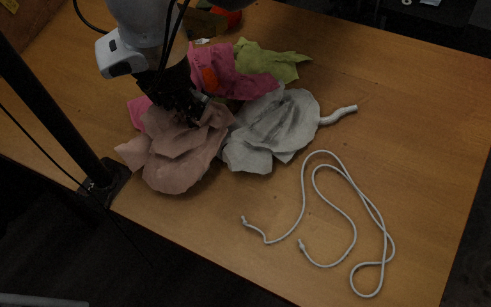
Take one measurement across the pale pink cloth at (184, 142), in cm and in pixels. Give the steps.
Real size ≈ 14.4 cm
Edge pixels: (146, 111), (209, 163)
Size in pixels = √((209 − 146)² + (163 − 111)²) = 82 px
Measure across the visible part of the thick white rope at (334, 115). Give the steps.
Real size ≈ 8.0 cm
Edge pixels: (318, 124), (356, 105)
Size in pixels = √((356 − 318)² + (124 − 105)²) = 42 px
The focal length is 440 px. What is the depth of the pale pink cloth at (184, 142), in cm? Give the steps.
Depth = focal length × real size ÷ size in pixels = 440 × 14.4 ÷ 82 = 77.3 cm
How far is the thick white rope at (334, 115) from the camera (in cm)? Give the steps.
Depth = focal length × real size ÷ size in pixels = 440 × 8.0 ÷ 42 = 83.8 cm
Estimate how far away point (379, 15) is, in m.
1.49
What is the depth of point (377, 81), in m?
0.86
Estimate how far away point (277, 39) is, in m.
0.95
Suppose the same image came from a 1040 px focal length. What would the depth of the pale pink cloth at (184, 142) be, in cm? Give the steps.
Depth = focal length × real size ÷ size in pixels = 1040 × 14.4 ÷ 82 = 182.6 cm
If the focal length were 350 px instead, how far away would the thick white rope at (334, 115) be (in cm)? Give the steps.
Depth = focal length × real size ÷ size in pixels = 350 × 8.0 ÷ 42 = 66.7 cm
